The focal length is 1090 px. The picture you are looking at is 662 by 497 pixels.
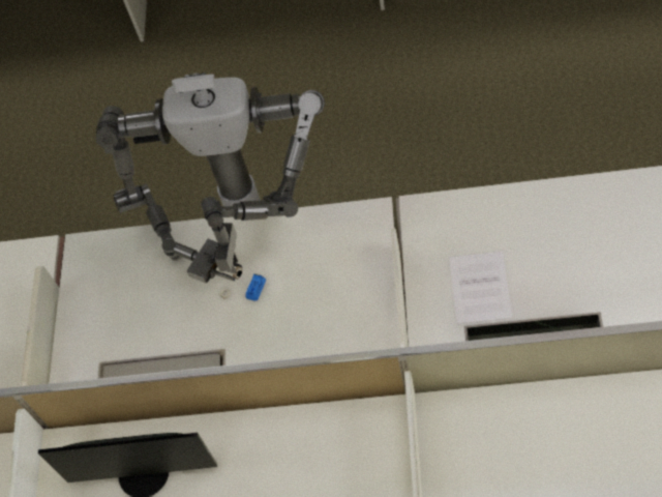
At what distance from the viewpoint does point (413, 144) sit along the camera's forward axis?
5678 mm

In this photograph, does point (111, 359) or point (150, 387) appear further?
point (111, 359)

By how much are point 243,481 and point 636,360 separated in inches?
58.08

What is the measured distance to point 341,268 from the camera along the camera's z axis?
4.35 meters

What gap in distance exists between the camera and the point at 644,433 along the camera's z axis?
3.82 m

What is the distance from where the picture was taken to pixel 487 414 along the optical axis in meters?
3.94

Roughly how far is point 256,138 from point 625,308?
8.052 feet

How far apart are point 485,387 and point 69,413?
1.55 metres

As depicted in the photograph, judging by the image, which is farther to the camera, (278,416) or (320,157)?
(320,157)

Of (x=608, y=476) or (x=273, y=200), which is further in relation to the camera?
(x=273, y=200)

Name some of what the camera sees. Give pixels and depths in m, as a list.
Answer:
- white paper sheet (473,301): 4.182 m
- black monitor (134,462): 3.861 m
- white panel (400,322): 3.952 m

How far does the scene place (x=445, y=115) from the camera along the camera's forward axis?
5748mm

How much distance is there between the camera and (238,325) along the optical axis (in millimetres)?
4275

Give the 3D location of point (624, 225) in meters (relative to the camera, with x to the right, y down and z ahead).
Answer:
(1.145, -0.091, 4.269)

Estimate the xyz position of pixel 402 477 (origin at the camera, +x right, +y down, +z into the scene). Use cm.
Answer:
(25.3, 80.8, 385.4)

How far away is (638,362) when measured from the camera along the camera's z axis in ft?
12.90

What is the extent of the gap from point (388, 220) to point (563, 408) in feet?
3.45

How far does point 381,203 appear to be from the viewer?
14.713 feet
